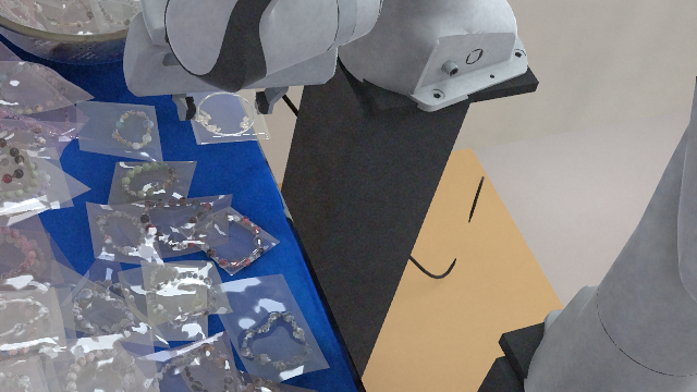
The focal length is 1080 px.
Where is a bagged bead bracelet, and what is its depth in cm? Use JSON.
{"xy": [163, 296], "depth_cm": 95.3}
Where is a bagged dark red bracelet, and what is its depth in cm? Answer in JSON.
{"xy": [159, 235], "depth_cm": 99.0}
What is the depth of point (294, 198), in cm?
143.3
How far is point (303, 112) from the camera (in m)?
1.34
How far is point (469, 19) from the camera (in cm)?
114.3
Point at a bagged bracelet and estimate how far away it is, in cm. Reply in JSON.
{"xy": [284, 350], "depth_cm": 95.4}
